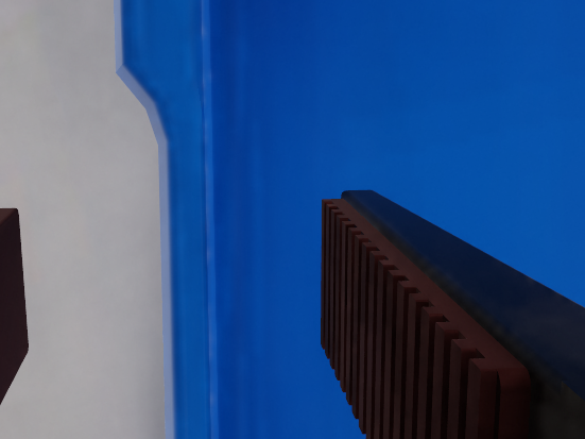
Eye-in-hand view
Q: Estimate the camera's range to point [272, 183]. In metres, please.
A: 0.222 m
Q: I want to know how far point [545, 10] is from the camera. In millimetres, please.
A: 242 mm
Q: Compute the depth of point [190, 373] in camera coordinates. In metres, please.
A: 0.141 m
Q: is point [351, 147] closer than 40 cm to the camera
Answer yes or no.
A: Yes
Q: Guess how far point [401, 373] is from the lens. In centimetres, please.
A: 7.9 cm
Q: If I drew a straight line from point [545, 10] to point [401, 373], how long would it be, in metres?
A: 0.185 m
